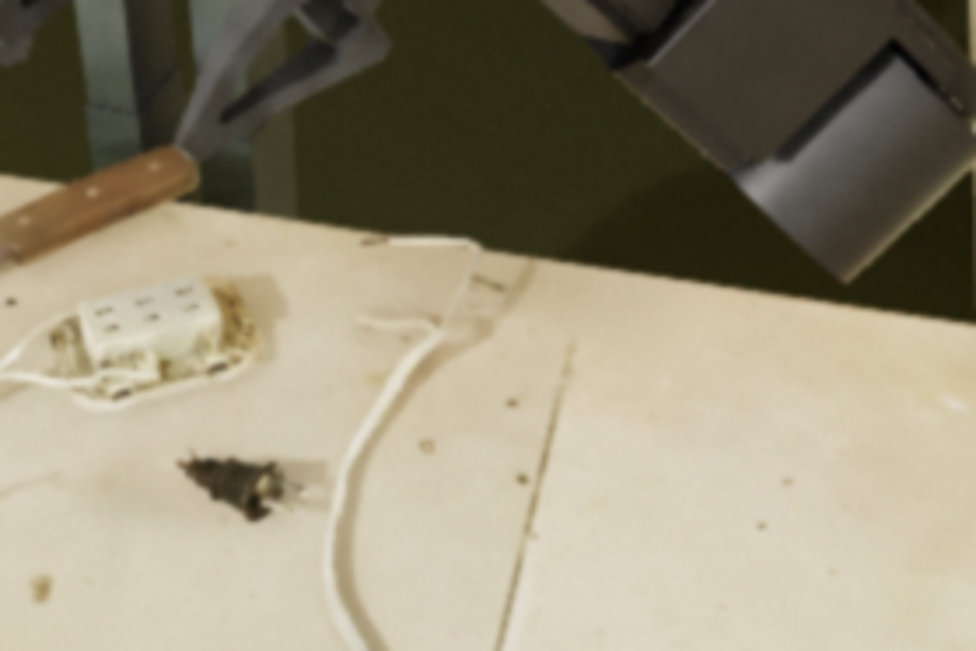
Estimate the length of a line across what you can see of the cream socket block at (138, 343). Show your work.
True size ≈ 10.0 cm
Edge pixels: (59, 365), (248, 314)
Size in pixels = √((248 − 59)² + (365 − 314)²) = 196 px
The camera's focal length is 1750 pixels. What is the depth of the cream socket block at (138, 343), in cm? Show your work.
Distance from the camera = focal length × true size / size in pixels = 1750 × 10.0 / 196 = 89.3 cm
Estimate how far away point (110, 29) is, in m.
1.275
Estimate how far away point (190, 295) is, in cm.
87.8
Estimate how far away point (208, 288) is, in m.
0.881
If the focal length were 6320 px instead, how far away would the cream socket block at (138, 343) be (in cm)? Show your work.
Distance from the camera = focal length × true size / size in pixels = 6320 × 10.0 / 196 = 322.4 cm
